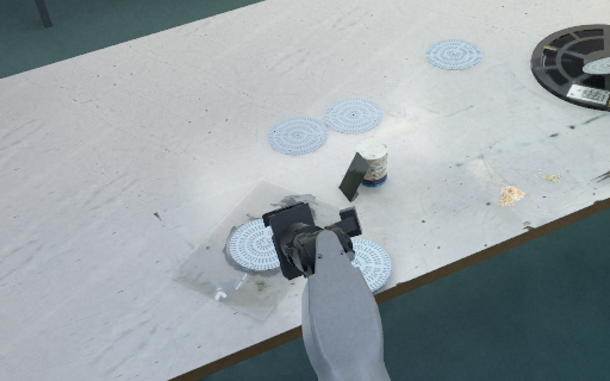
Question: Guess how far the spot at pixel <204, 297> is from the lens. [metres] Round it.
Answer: 1.3

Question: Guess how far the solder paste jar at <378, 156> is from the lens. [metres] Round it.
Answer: 1.5

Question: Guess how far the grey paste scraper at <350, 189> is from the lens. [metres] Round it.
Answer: 1.5

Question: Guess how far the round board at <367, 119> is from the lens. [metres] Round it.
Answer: 1.7

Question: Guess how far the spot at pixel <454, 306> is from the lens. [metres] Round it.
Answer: 2.3

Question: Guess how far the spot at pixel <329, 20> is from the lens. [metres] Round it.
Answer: 2.0

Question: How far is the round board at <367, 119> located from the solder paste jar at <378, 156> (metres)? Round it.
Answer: 0.2

